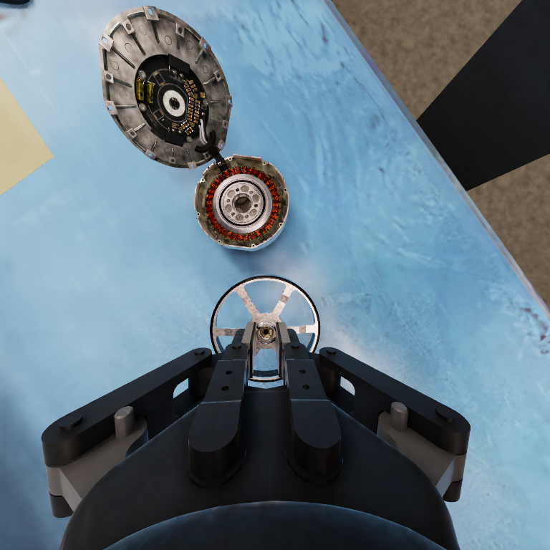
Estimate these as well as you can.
Q: the depth at the motor housing seen at (175, 82)?
A: 6.3 in.
Q: the depth at pixel (319, 372)?
A: 4.0 in.
Q: the depth at pixel (305, 209)?
A: 9.2 in.
Q: the depth at pixel (429, 177)?
A: 9.1 in.
Q: the depth at pixel (547, 31)?
A: 7.1 in.
